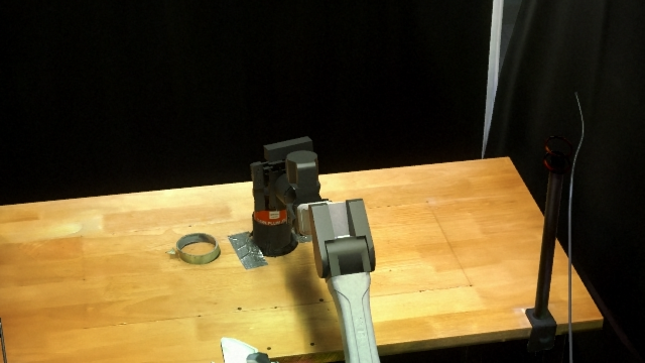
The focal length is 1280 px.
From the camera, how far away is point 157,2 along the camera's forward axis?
2.821 metres

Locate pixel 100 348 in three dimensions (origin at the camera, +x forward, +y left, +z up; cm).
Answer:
(234.9, 40.9, -30.7)

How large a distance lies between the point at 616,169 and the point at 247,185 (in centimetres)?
79.8

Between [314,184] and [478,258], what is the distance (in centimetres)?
43.7

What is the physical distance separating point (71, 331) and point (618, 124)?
3.726 feet

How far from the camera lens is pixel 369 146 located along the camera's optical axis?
124.02 inches

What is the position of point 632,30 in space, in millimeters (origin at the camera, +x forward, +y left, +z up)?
(2414, -587, 285)

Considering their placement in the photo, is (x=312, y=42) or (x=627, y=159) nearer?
(x=627, y=159)

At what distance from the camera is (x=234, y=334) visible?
238.6cm

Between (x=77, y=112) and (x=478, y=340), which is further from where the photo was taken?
(x=77, y=112)

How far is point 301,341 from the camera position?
237.0 centimetres

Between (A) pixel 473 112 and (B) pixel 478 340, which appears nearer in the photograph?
(B) pixel 478 340

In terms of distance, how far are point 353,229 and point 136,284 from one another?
0.599 meters

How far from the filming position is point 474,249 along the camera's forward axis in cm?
261.8

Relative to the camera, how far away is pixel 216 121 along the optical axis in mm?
2994

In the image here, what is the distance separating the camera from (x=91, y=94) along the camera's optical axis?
115.01 inches

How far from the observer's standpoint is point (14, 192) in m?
3.024

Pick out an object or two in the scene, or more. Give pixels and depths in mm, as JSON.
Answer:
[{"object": "black cup holder", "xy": [254, 247], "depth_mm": 2607}]
